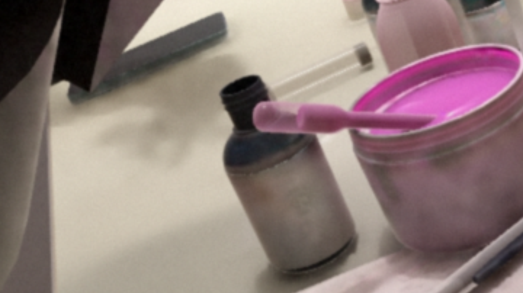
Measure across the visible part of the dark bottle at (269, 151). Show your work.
Physical span ≈ 10.3 cm
Edge pixels: (236, 79), (323, 265)
Apparent span = √((323 - 236)² + (265 - 79)²) = 205 px
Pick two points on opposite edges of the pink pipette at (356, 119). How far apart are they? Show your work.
Physical span ≈ 8.6 cm
Edge pixels: (252, 115), (428, 123)
Apparent span = √((428 - 252)² + (123 - 115)²) = 176 px
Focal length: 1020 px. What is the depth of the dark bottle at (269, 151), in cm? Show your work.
Depth = focal length × physical span / apparent span = 1020 × 10.3 / 205 = 51.2 cm
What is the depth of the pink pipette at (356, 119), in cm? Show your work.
Depth = focal length × physical span / apparent span = 1020 × 8.6 / 176 = 49.8 cm
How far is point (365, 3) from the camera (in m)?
0.663
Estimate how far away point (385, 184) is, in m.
0.478
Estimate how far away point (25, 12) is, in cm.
16.8
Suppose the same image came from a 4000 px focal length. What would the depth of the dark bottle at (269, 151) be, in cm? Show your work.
Depth = focal length × physical span / apparent span = 4000 × 10.3 / 205 = 201.0 cm
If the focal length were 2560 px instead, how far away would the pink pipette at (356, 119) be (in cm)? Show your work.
Depth = focal length × physical span / apparent span = 2560 × 8.6 / 176 = 125.1 cm
